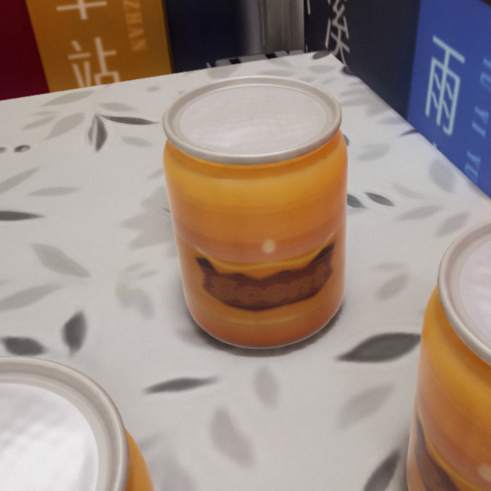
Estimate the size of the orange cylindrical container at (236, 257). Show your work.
Actual size ≈ 10.3 cm
Opposite edges: (255, 75), (255, 348)
Size in the image = 348 - 75 = 273 px
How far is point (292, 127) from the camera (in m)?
0.22
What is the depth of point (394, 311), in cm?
27.3
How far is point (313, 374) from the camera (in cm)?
24.6
